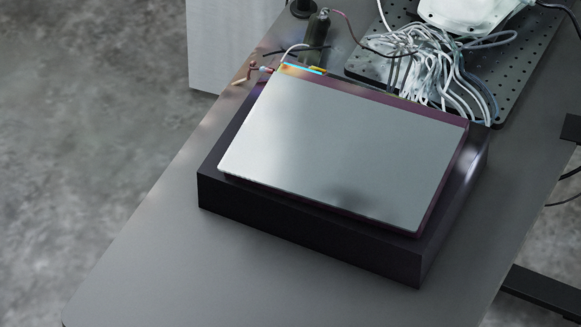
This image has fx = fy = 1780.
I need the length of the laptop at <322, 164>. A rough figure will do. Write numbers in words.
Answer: Thirty-five centimetres
